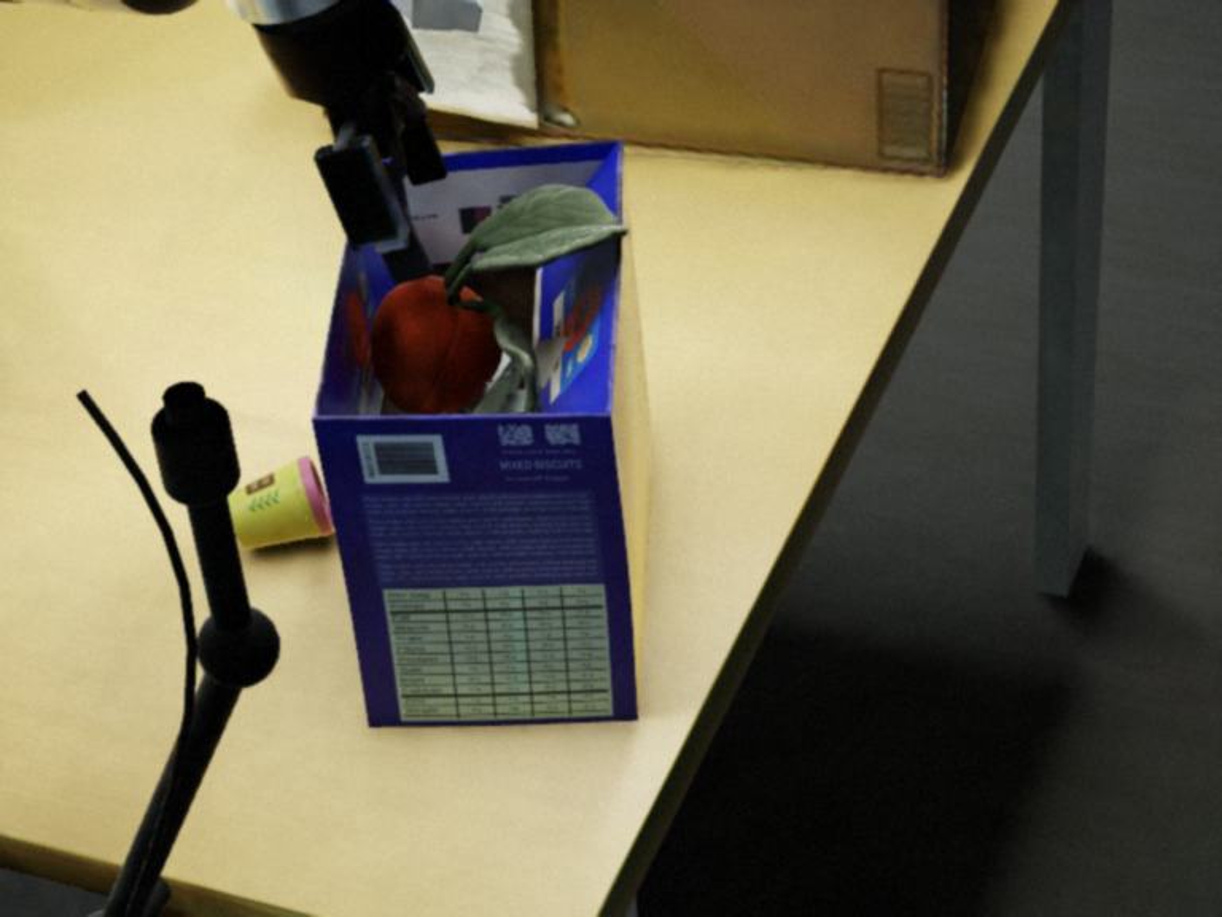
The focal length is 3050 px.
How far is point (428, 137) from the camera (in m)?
1.73
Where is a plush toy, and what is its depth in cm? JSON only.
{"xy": [452, 357], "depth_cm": 172.5}
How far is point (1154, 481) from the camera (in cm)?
299.4
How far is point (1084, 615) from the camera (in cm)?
285.7
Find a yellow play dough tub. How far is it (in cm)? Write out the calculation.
Pixel: (276, 521)
Endpoints: (259, 477), (281, 542)
Size in the image = √((281 - 259)² + (542 - 477)²) = 69 px
Physical size ≈ 4.3 cm
Depth = focal length × physical size / size in the image = 3050 × 4.3 / 69 = 190.1 cm
